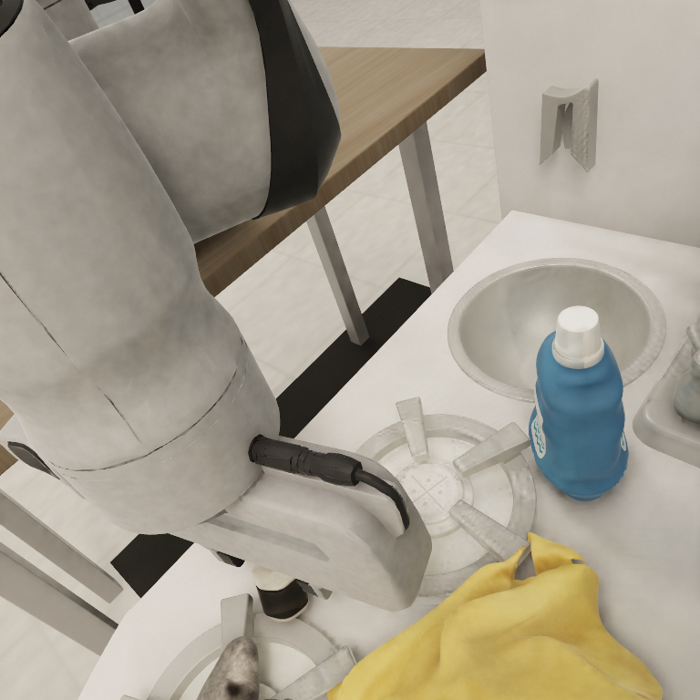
Prompt: The blue detergent bottle at (576,407) — depth, in inches?
Response: 11.7 inches

Prompt: I want to know how far the blue detergent bottle at (576,407) is from the spot at (208,309). (Unit: inches)
Response: 7.6 inches

Prompt: i need the depth for the spot at (678,487)
(Unit: inches)
Response: 13.5 inches

Prompt: For this image, is the camera closer to the spot at (303,585) or not, when compared with the spot at (102,618)?
Response: Yes

Prompt: Please tell me the depth of the spot at (519,233) as seen from the camera. (Unit: inches)
Response: 21.6 inches

